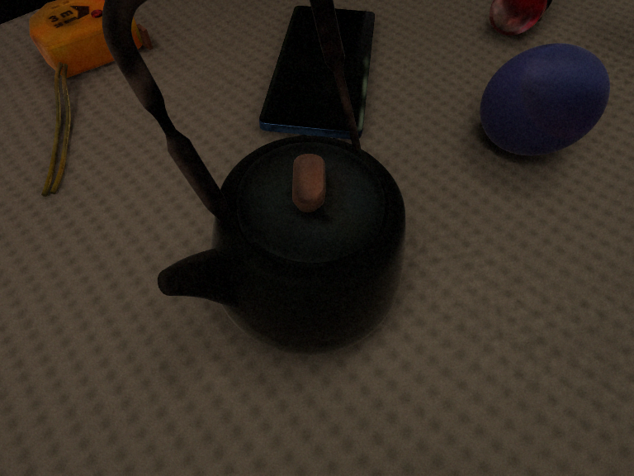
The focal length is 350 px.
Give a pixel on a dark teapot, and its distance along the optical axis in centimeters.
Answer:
(290,305), 13.9 centimeters

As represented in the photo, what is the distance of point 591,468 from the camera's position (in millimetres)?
166

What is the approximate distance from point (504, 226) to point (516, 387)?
0.09 m

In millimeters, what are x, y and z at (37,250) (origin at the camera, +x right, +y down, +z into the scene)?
(-168, 8, 196)

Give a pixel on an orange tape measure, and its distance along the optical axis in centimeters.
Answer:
(59, 42), 25.3 centimeters

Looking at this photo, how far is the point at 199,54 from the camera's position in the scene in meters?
0.30

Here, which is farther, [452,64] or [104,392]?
[452,64]

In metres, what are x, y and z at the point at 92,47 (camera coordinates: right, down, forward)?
(-0.181, -0.153, 0.269)

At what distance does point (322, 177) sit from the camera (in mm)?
129

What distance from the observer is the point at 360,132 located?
9.88 inches

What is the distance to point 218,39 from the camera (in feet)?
1.02

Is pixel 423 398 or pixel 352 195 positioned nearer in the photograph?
pixel 352 195

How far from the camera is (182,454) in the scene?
153 mm

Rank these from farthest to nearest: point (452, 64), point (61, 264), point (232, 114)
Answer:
point (452, 64), point (232, 114), point (61, 264)

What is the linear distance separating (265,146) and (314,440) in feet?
0.45

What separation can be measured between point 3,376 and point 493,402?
0.24 meters

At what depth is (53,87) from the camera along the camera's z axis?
0.27m

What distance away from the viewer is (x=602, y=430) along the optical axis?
17.4 cm

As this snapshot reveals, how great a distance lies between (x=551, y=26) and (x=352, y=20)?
0.18 meters

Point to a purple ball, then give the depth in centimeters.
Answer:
(535,120), 21.4 centimeters
